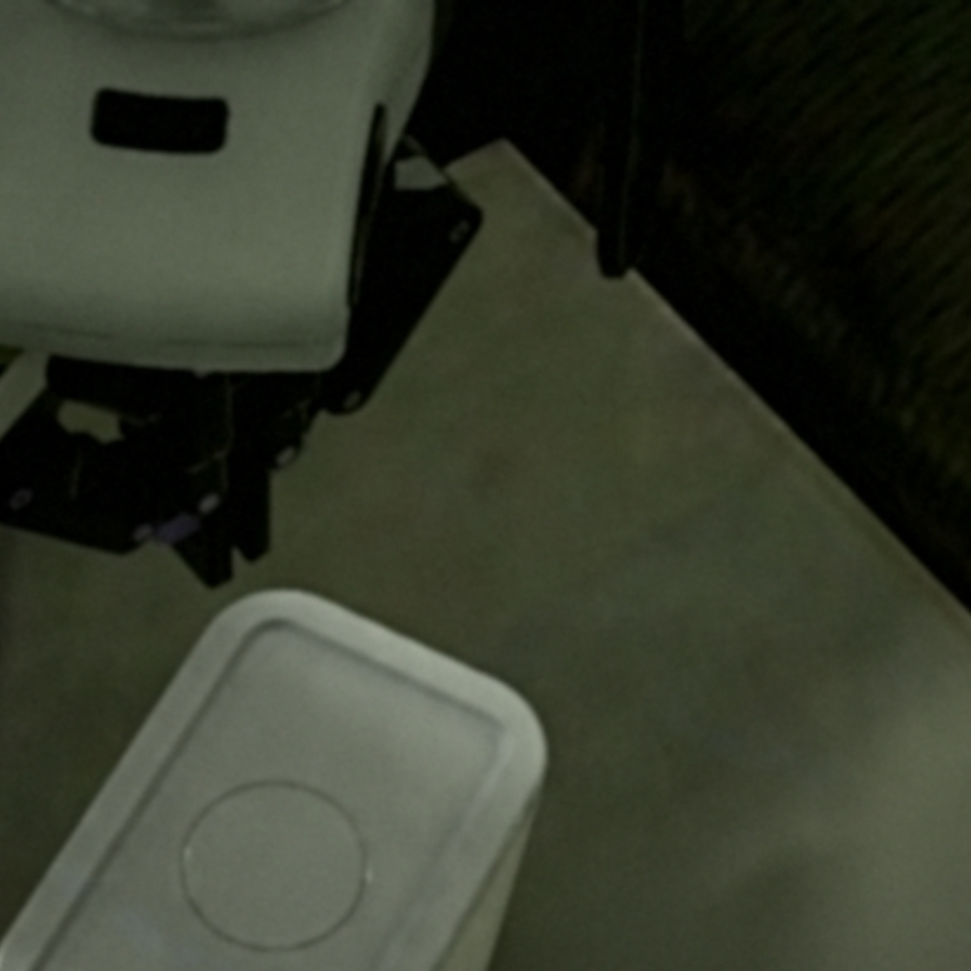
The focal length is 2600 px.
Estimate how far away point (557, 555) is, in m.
0.948
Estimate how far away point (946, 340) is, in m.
1.046
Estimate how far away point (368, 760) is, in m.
0.722
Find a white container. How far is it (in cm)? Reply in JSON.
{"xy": [345, 854], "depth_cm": 70.7}
